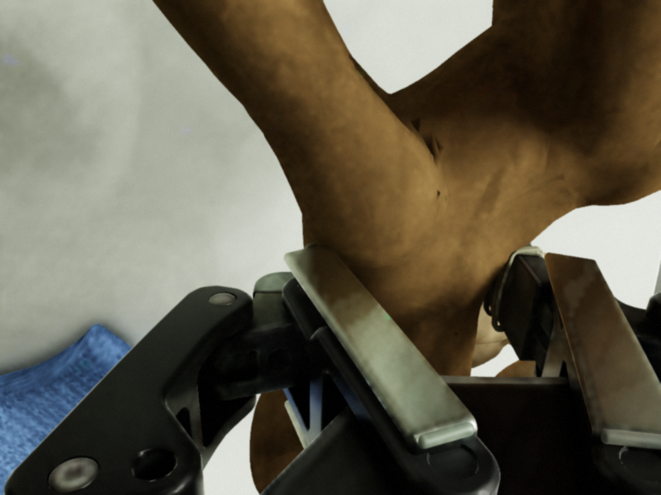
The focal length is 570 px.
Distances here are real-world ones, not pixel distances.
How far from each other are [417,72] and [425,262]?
0.11 meters

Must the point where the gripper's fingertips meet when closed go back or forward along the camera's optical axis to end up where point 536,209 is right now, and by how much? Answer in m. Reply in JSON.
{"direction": "back", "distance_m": 0.034}

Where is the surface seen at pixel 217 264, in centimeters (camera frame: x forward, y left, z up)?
(24.7, 4.9, -0.7)

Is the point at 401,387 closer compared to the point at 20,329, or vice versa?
the point at 401,387

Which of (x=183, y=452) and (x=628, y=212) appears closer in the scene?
(x=183, y=452)

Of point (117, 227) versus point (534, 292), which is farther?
point (117, 227)

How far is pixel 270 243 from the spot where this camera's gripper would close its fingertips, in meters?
0.09

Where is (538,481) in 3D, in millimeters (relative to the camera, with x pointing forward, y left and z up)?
(77, -28, -32)

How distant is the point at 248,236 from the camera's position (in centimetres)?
24.1

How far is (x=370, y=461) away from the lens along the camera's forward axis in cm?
8.0

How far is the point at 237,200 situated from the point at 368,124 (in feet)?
0.43

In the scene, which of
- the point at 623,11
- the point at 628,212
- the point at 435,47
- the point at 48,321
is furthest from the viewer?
the point at 48,321

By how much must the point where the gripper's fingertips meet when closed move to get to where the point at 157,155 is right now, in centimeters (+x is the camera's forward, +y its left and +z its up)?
(5.6, 9.2, 3.8)

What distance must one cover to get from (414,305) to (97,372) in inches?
6.70

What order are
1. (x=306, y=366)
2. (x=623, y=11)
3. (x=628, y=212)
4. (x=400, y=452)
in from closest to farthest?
(x=400, y=452) < (x=623, y=11) < (x=306, y=366) < (x=628, y=212)

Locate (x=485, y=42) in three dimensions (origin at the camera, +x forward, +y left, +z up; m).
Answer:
(0.128, -0.035, 0.046)

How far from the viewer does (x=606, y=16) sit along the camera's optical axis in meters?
0.10

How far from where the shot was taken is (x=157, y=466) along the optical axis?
0.08m

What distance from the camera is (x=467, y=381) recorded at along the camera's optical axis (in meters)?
0.10

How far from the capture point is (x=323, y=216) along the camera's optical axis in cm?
11.8

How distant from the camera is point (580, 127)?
0.12 metres

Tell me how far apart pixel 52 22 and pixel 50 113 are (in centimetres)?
3.4

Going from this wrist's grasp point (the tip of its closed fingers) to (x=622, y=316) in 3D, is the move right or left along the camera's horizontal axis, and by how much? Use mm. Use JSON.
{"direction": "right", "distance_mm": 29}

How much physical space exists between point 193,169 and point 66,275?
0.255ft

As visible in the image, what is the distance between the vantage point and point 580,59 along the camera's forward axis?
0.347 feet

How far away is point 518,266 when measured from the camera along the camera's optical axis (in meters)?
0.14

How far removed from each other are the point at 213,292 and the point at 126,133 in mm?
132
